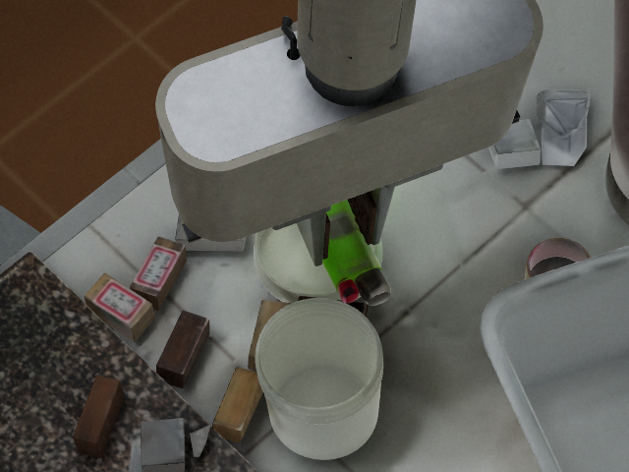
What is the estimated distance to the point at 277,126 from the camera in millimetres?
742

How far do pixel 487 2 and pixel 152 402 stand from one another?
259mm

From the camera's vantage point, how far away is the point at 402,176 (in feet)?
2.69

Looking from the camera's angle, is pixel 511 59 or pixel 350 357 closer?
pixel 511 59

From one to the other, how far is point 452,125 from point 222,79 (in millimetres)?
99

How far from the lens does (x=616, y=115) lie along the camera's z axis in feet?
2.93

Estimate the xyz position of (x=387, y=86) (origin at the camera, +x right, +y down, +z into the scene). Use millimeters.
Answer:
(28, -56, 742)

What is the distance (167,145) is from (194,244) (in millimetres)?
209

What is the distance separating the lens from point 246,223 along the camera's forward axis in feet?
2.61

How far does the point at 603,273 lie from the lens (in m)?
0.85

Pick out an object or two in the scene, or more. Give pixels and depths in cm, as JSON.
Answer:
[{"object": "crumpled paper", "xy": [569, 144], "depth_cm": 97.1}, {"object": "dark block", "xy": [175, 368], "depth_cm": 90.5}, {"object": "tape roll", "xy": [552, 244], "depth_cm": 93.3}, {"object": "labelled wooden block", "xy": [105, 294], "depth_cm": 92.8}, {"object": "off-white plastic container", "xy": [336, 386], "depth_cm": 91.4}, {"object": "grey block", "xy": [165, 458], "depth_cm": 87.2}]

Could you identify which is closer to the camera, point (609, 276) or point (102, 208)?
point (609, 276)

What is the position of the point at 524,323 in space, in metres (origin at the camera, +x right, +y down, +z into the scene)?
(0.092, 0.038, 0.861)

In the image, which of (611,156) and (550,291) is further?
(611,156)

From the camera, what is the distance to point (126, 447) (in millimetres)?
890

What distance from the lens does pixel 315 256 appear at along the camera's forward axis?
897 mm

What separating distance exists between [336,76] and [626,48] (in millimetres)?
171

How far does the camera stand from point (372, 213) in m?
0.88
